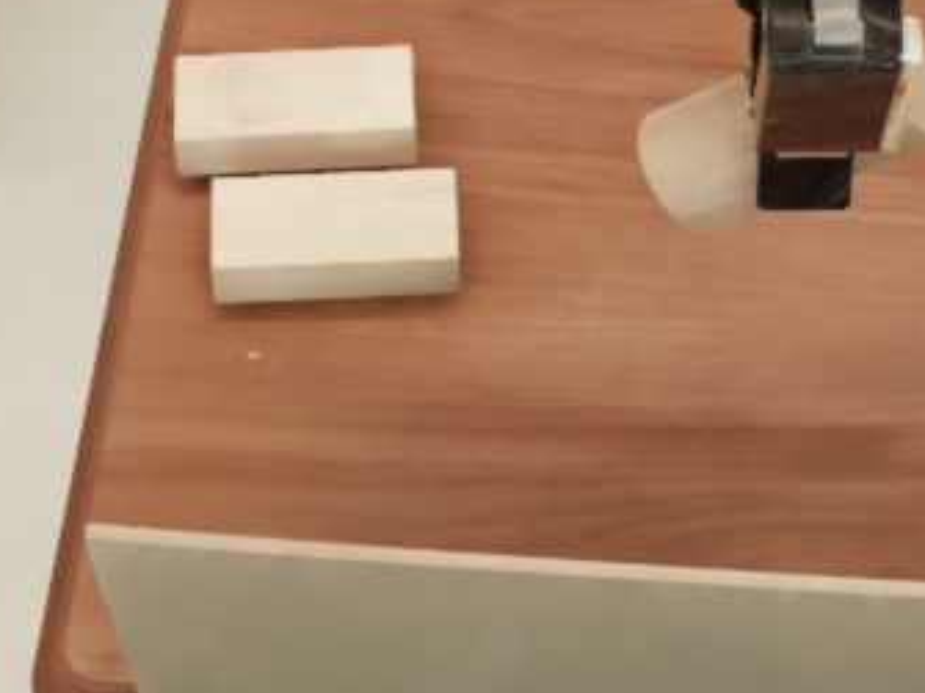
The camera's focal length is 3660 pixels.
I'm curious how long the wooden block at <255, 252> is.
~59mm
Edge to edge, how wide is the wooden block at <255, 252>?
~31mm
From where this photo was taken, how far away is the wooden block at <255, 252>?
~884mm
